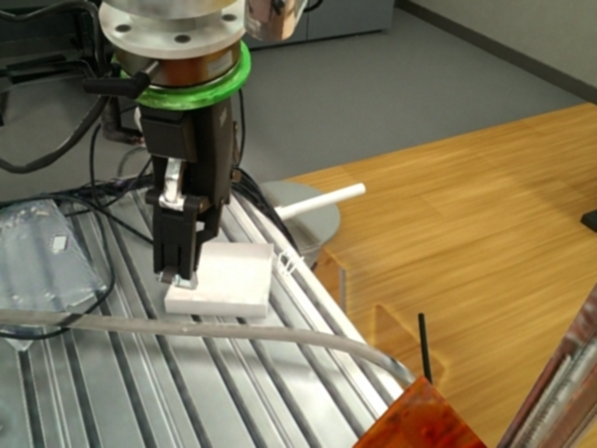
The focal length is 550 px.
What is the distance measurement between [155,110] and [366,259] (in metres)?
1.477

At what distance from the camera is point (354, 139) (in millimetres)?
2392

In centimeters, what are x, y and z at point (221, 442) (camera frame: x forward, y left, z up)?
(45.3, 6.3, -18.0)

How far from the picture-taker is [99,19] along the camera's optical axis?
1.105 ft

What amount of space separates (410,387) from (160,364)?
237 mm

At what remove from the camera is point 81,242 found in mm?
661

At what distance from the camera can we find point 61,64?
204.6 centimetres

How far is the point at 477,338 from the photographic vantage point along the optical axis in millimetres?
1527

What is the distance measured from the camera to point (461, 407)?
1.352 metres

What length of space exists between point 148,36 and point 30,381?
1.166 feet

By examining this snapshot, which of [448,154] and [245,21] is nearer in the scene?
[245,21]

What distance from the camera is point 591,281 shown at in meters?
1.730

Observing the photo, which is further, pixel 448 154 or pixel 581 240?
pixel 448 154

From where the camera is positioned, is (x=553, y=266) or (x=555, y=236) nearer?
(x=553, y=266)

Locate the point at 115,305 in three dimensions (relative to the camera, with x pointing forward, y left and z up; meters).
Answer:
(0.567, 0.189, -0.084)

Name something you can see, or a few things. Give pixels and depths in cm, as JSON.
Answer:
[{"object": "black cable", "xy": [23, 200], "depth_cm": 65.3}]

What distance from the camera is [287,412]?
0.477 m

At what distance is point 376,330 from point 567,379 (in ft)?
4.136
